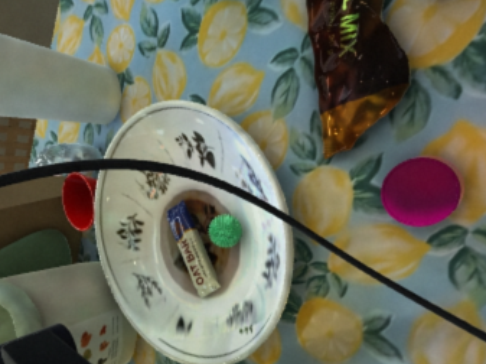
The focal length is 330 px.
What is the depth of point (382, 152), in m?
0.311
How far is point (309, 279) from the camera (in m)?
0.378
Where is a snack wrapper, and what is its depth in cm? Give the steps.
Position in the image: (343, 31)
Opposite edges: (313, 48), (395, 37)
Apparent size = √((395 − 313)² + (48 − 37)²) = 83 px
True size ≈ 7.2 cm
Depth = focal length × true size / apparent size = 330 × 7.2 / 83 = 28.6 cm
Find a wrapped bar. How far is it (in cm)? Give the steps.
Position in the image: (188, 230)
Opposite edges: (174, 205), (210, 293)
Apparent size = √((210 − 174)² + (293 − 205)²) = 95 px
True size ≈ 13.3 cm
Depth = focal length × true size / apparent size = 330 × 13.3 / 95 = 46.2 cm
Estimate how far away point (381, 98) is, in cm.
28.4
